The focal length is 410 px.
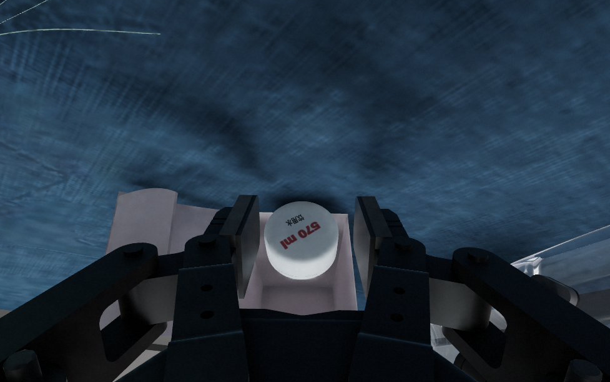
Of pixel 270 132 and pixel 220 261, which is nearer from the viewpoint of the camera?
pixel 220 261

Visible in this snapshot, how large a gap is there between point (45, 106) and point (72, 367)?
0.090 m

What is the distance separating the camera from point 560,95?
0.127 m

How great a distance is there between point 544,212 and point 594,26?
0.113 m

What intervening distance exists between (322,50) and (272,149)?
0.051m

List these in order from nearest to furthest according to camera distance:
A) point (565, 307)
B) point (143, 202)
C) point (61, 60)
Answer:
point (565, 307) → point (61, 60) → point (143, 202)

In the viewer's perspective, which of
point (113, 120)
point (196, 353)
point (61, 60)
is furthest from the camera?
point (113, 120)

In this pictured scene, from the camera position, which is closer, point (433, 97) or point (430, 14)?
point (430, 14)

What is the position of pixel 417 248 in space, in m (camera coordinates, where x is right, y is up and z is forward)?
(0.031, -0.016, 0.112)

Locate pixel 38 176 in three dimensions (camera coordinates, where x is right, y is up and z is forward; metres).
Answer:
(-0.115, 0.006, 0.177)

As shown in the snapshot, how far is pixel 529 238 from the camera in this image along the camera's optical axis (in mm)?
224

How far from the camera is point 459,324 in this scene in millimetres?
109

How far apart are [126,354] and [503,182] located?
0.153 metres

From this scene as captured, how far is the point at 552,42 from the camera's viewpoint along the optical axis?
11.0 cm

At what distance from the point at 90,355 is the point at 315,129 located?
9.4cm

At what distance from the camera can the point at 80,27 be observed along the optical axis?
10.9 centimetres

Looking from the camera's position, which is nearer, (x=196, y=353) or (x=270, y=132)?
(x=196, y=353)

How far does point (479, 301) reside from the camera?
105 millimetres

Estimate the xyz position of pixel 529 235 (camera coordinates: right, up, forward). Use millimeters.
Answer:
(121, -24, 221)

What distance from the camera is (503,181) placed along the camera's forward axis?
0.172 metres

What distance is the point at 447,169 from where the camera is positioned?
0.165 meters

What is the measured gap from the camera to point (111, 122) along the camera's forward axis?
0.143 meters
